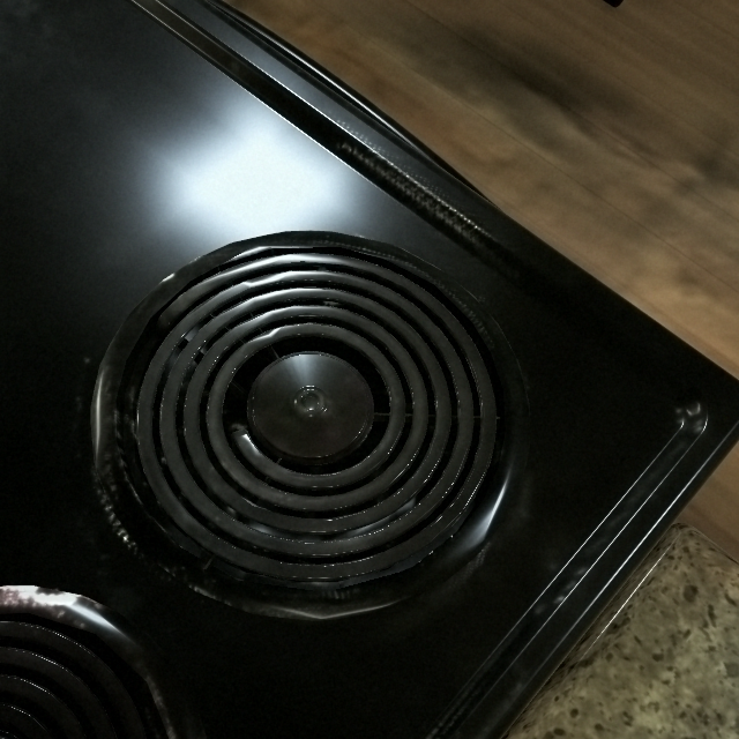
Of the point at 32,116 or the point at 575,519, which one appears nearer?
the point at 575,519

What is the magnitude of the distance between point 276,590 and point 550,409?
0.576ft

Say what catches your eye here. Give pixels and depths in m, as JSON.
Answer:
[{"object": "stove coil", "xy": [291, 413], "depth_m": 0.551}]

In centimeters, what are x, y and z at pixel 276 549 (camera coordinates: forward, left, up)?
(51.3, 4.4, -8.6)

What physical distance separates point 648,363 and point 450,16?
5.184 ft

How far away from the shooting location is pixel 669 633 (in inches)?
22.40

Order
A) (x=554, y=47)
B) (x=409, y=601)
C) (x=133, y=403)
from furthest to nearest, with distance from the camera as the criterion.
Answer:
(x=554, y=47), (x=133, y=403), (x=409, y=601)

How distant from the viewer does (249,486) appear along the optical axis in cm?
52.9

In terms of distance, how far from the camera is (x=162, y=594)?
51.3cm

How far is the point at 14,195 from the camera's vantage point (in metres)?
0.62

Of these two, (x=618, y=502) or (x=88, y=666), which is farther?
(x=618, y=502)

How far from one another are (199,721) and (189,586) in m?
0.06

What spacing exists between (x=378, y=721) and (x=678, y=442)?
0.21 metres

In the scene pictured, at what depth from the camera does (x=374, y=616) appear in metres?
0.52

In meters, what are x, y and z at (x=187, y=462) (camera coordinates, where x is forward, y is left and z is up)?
(0.576, 0.097, -0.050)

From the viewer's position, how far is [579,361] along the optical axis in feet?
1.94

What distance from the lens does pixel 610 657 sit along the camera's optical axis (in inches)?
22.06

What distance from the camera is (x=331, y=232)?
0.62m
